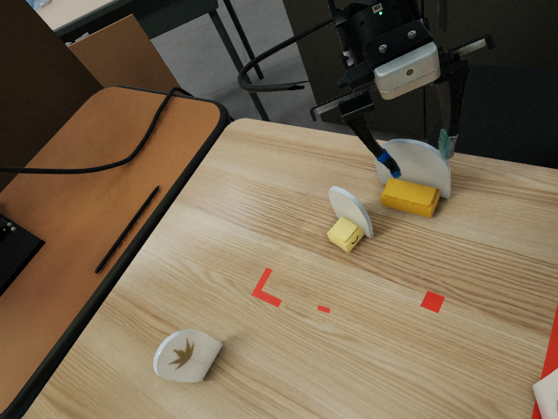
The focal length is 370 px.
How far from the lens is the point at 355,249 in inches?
18.28

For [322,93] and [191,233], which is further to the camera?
[322,93]

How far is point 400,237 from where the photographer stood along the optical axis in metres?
0.453

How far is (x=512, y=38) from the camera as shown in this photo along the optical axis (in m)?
0.926

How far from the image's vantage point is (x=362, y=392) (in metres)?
0.377

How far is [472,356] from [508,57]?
0.918 meters

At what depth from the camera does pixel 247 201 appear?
0.567 meters

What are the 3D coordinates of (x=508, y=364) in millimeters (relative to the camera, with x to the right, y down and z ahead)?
(219, 147, 349)

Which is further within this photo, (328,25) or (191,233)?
(328,25)

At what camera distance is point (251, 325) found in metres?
0.457

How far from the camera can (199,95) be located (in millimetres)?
2127

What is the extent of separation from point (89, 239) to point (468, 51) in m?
0.610

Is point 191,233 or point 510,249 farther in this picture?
point 191,233

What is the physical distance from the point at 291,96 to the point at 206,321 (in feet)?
5.090

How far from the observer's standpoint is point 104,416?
45.8 cm

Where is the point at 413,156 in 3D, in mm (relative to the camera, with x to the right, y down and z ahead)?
(152, -61, 416)

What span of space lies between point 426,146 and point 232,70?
6.412 feet
